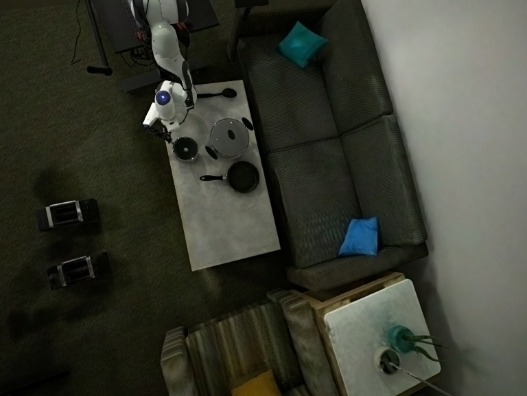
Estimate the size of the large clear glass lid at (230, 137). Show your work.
Real size: about 23.4 cm
Endpoints: (209, 137), (249, 137)
Size in pixels = 249 - 209 = 40 px
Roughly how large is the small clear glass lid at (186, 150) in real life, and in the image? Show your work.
Real size: about 15.3 cm
Endpoints: (176, 139), (194, 158)
Size in pixels = sqrt((194 - 176)^2 + (158 - 139)^2) = 26 px
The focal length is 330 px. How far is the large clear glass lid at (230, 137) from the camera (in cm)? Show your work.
Depth = focal length * real size / size in pixels = 330 * 23.4 / 40 = 193.0 cm
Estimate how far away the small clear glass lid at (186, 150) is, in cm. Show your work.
Depth = focal length * real size / size in pixels = 330 * 15.3 / 26 = 194.2 cm
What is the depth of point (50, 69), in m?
2.34
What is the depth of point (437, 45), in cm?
173.2
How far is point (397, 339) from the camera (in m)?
1.85
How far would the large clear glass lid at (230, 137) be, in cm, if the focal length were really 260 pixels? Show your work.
Depth = focal length * real size / size in pixels = 260 * 23.4 / 40 = 152.1 cm
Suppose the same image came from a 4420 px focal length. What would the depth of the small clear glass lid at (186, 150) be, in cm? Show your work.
Depth = focal length * real size / size in pixels = 4420 * 15.3 / 26 = 2601.0 cm
